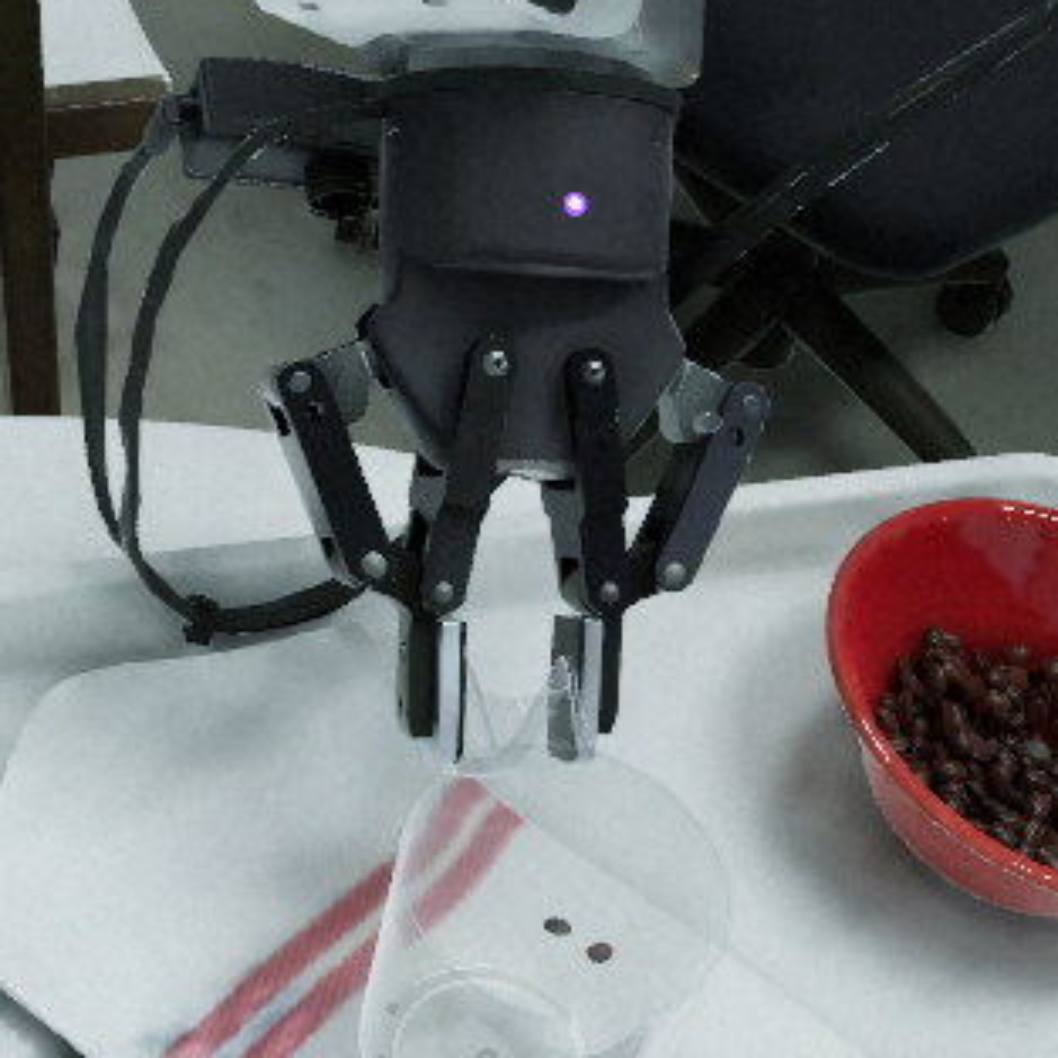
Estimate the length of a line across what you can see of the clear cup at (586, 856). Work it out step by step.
Actual size ≈ 7.9 cm
Endpoints: (396, 856), (722, 856)
Size in pixels = 722 - 396 = 326 px
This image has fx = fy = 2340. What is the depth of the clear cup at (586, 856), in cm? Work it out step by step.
Distance = focal length × actual size / size in pixels = 2340 × 7.9 / 326 = 56.7 cm
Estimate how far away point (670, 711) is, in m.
0.744
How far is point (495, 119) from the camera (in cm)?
57.1
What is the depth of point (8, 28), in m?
1.225
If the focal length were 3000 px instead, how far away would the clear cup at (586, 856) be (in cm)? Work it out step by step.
Distance = focal length × actual size / size in pixels = 3000 × 7.9 / 326 = 72.7 cm
